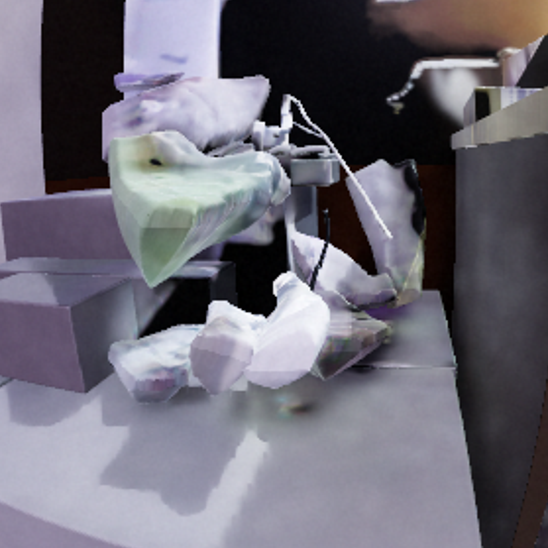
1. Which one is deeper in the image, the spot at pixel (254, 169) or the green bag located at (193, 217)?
The spot at pixel (254, 169), it's more distant.
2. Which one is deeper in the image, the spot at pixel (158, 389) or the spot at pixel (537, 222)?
The spot at pixel (158, 389), it's more distant.
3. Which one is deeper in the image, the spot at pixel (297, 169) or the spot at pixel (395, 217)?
The spot at pixel (395, 217), it's more distant.
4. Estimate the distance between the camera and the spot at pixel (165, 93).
Estimated at 68.4 cm.
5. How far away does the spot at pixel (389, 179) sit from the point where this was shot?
Maybe 64.2 cm.
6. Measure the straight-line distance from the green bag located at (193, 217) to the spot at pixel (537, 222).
Around 24.8 cm, point to point.
